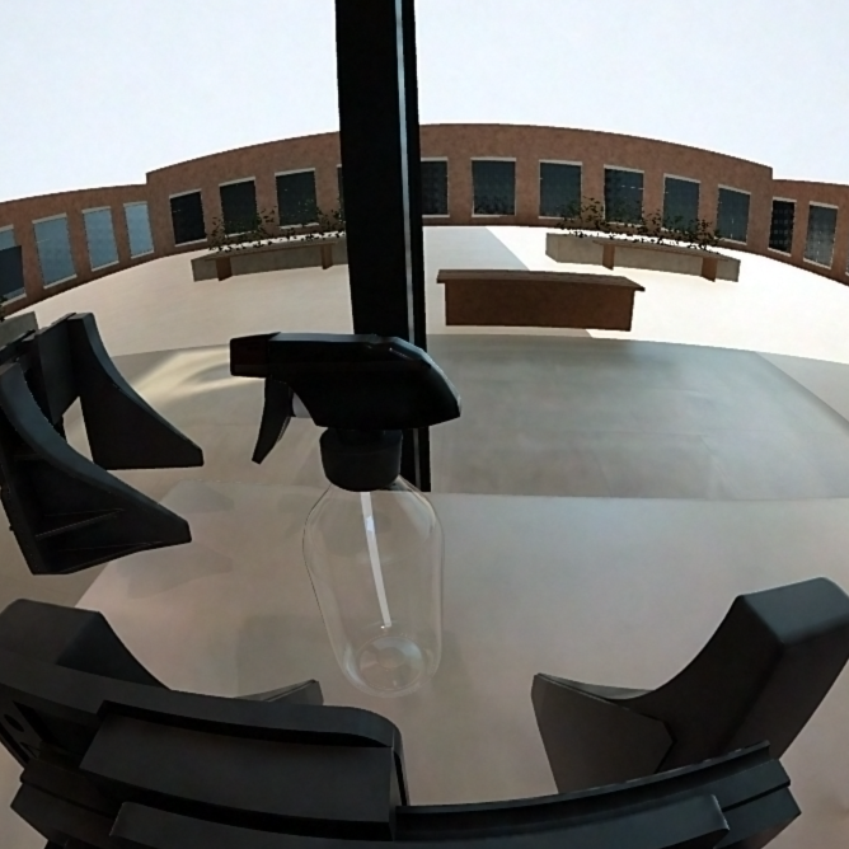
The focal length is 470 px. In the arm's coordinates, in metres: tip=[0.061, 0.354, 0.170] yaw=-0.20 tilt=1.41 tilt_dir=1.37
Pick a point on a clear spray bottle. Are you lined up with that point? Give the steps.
Clear spray bottle: pixel (371, 536)
Where the gripper would land if lowered straight down: (432, 776)
Gap right in the picture: about -0.020 m
Gap up in the picture: about 0.051 m
Picture right, in the arm's axes = (cos(yaw), sin(yaw)) = (cos(-0.20), sin(-0.20)) = (0.980, -0.199)
Picture up, in the arm's axes = (-sin(yaw), cos(yaw)) = (0.199, 0.980)
Move = gap right * picture right + gap up * picture up = -0.020 * (0.980, -0.199) + 0.051 * (0.199, 0.980) = (-0.009, 0.054) m
New position = tip + move = (0.061, 0.354) + (-0.009, 0.054) = (0.052, 0.408) m
Distance to move = sqrt((-0.009)^2 + 0.054^2) = 0.055 m
Lined up (within 0.02 m)? 0.055 >= 0.02, so no
